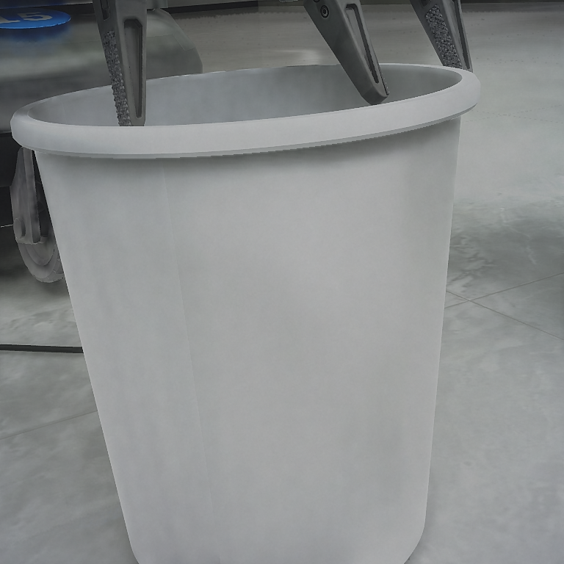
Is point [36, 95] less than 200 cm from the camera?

yes

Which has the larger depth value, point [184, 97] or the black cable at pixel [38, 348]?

black cable at pixel [38, 348]

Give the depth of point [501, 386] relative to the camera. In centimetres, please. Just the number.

63.5

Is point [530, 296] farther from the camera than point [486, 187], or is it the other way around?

point [486, 187]

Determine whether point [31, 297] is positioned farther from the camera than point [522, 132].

no

